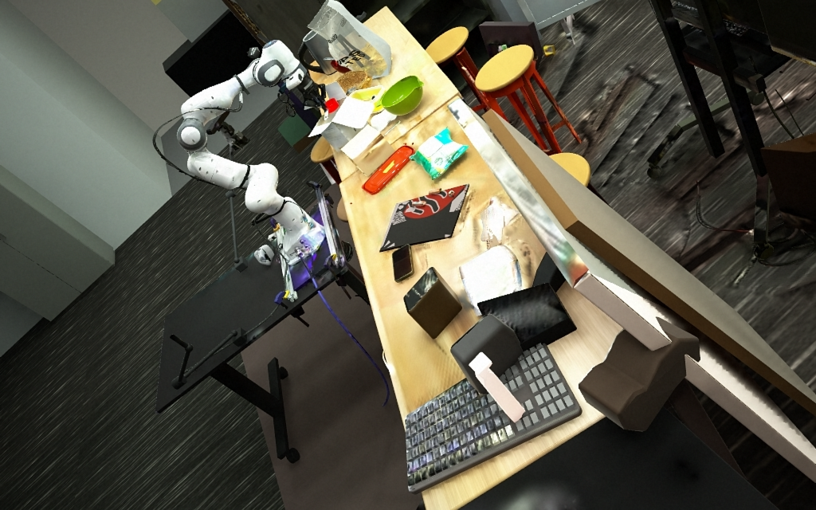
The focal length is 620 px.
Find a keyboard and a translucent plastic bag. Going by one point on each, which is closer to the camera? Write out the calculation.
Keyboard: pixel (445, 451), depth ~ 135.6 cm
Translucent plastic bag: pixel (367, 58), depth ~ 293.3 cm
Depths: 135.6 < 293.3
Closer to the camera: keyboard
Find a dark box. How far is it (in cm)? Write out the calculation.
Position in the image: (423, 297)
Edges: (414, 284), (451, 321)
Size in pixels = sqrt((451 - 414)**2 + (321 - 284)**2) = 52 px
Real size ~ 14.3 cm
Depth = focal length * real size / size in pixels = 620 * 14.3 / 52 = 170.5 cm
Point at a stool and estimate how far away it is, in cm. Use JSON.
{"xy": [507, 77], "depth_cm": 289.9}
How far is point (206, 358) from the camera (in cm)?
240.2
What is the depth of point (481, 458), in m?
1.299
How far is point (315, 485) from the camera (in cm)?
289.8
